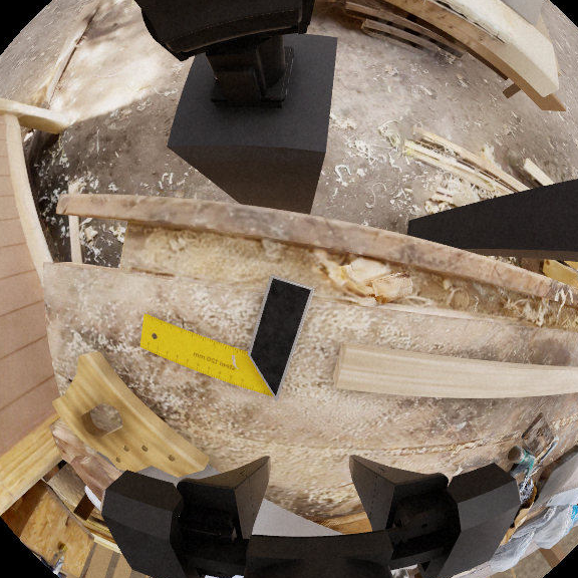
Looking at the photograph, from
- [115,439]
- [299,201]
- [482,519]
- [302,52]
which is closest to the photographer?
[482,519]

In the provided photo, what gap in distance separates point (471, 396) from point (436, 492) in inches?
5.90

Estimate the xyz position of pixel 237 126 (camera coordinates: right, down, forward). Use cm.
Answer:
(-4.5, -13.6, 18.7)

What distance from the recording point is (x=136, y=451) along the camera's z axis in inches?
7.79

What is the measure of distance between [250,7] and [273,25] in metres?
0.024

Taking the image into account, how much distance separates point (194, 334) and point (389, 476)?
0.173 meters

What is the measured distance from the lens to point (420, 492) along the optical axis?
83 mm

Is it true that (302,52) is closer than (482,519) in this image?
No

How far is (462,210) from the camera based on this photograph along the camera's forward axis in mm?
667

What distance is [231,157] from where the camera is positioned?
22.0 centimetres

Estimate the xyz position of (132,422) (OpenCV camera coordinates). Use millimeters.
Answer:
(-152, 129, 199)

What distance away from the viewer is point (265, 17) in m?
0.074

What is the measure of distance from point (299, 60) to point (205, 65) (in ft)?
0.299

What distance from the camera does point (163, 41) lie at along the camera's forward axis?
0.070 meters

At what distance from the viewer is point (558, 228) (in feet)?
0.978

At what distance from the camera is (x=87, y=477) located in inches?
7.51

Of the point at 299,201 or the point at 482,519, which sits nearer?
the point at 482,519
